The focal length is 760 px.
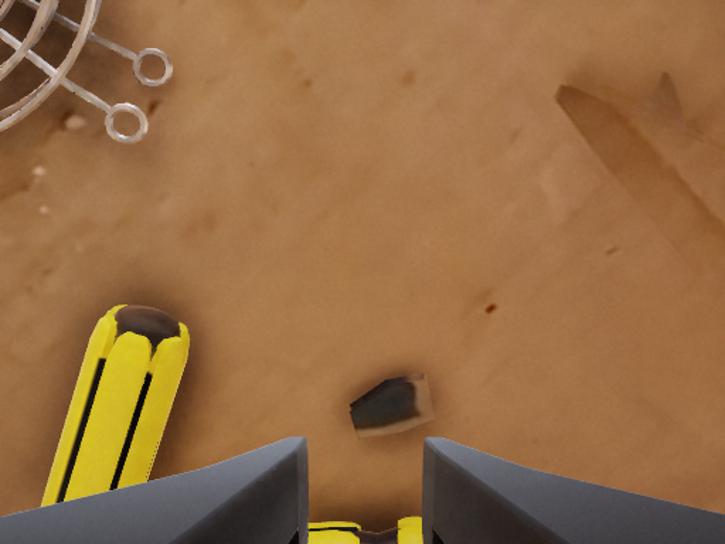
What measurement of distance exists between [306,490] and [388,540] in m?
0.076

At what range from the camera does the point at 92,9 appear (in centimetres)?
14.4

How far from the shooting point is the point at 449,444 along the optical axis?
3.72 inches

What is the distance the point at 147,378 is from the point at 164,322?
0.012 metres

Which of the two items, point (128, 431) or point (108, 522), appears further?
point (128, 431)

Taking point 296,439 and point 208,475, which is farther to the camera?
point 296,439

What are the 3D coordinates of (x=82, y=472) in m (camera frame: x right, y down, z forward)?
(-0.058, 0.042, 0.158)

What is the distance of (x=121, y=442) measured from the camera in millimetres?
157

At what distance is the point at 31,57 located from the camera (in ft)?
0.485

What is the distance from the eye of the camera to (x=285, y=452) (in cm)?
8.5

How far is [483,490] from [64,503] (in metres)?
0.032

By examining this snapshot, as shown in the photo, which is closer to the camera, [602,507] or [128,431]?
[602,507]

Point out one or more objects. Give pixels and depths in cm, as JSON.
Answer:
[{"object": "wire fan guard", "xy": [112, 112], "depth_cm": 15.3}]

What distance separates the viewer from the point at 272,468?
7.3cm

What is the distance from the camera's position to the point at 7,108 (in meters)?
0.153

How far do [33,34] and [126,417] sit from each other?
0.253ft

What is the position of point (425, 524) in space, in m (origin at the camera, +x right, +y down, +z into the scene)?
(0.009, 0.034, 0.102)

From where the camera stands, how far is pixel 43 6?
0.144 metres
